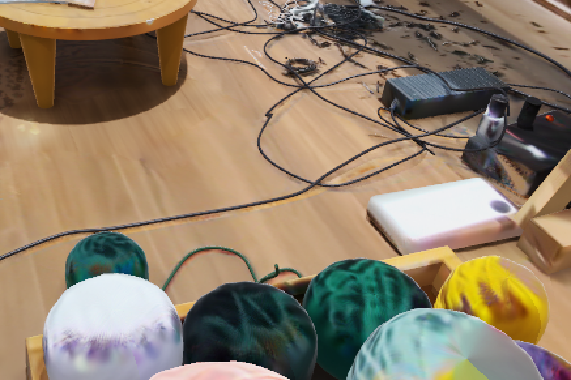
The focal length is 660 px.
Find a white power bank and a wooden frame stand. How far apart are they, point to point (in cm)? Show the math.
White power bank: pixel (454, 226), depth ≈ 77.2 cm
Wooden frame stand: pixel (553, 244), depth ≈ 74.0 cm
Offset in the image plane ≈ 10.1 cm
Depth offset = 77.2 − 74.0 = 3.2 cm
Total distance = √(offset in the image plane² + depth offset²) = √(10.1² + 3.2²) = 10.6 cm
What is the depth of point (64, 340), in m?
0.46
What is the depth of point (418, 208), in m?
0.79
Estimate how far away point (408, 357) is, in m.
0.35
